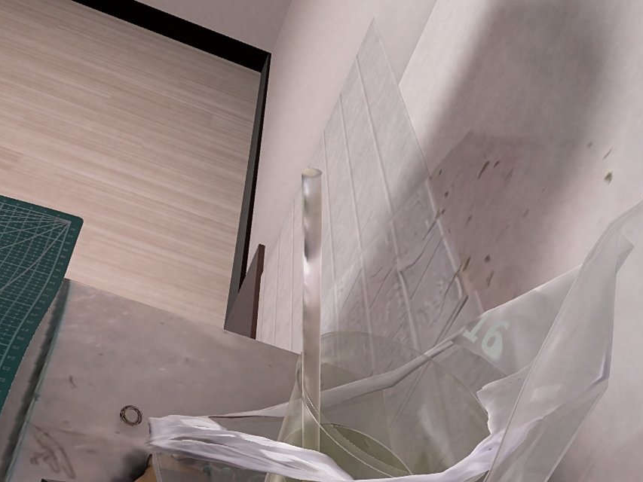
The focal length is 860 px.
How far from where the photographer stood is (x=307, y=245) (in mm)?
335

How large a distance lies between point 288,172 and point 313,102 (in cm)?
17.3

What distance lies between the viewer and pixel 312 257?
13.28 inches

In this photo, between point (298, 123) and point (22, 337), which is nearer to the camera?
point (22, 337)

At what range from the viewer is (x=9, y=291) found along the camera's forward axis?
52.8cm

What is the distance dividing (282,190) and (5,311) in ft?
5.040

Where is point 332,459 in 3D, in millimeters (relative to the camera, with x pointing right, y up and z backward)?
(4, -85, -335)

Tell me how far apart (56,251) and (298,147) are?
4.674ft

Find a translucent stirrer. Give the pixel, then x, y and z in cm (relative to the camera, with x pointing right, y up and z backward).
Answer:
(311, 210), at (-0.4, 1.2, -32.6)

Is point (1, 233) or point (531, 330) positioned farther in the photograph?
point (1, 233)

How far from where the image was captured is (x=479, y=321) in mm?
414

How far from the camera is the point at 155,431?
34.9 cm

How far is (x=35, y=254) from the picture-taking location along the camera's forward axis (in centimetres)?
58.7

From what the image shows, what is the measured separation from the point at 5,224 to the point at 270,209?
59.17 inches

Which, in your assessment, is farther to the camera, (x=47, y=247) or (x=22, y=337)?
(x=47, y=247)

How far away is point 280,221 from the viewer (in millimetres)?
1883

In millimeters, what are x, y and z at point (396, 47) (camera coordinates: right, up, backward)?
(114, 295, -1304)

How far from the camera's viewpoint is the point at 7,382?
44.5 centimetres
